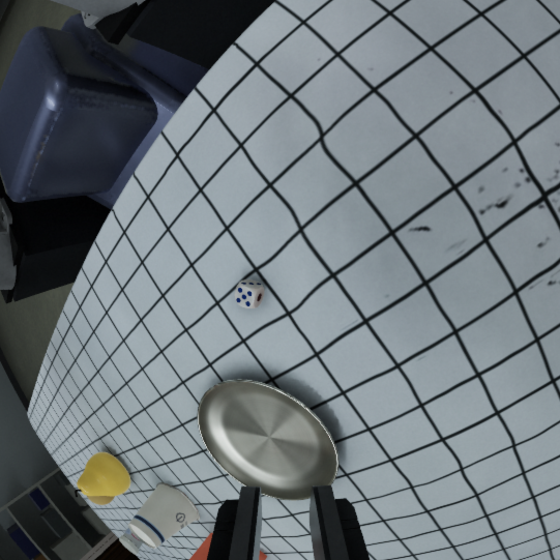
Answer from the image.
[request] Please tell me the depth of the yellow pear at pixel column 106, row 482 as seen from the camera. In inches, please.
[reply] 14.7
[request] Please tell me the depth of the white cup at pixel column 167, row 510 as seen from the camera. In inches, please.
[reply] 13.1
[request] distance pixel column 478, row 354 and the white cup at pixel column 167, row 510
In inches, please.
[reply] 15.9
